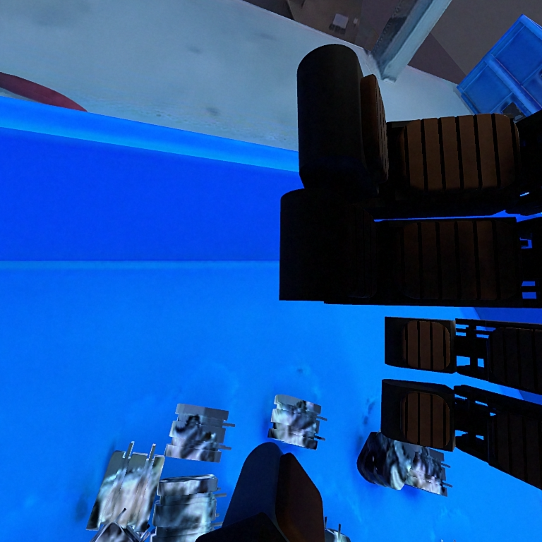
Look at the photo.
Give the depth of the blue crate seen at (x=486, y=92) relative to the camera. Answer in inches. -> Somewhere near 19.3 inches.
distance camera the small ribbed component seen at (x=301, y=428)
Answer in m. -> About 0.125 meters.
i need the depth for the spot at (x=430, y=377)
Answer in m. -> Looks like 0.183 meters.
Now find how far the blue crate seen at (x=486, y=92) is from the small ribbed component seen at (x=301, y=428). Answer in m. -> Roughly 0.658 meters in a straight line.
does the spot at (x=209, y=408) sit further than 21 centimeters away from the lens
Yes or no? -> no
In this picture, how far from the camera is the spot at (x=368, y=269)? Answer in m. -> Close to 0.053 meters.
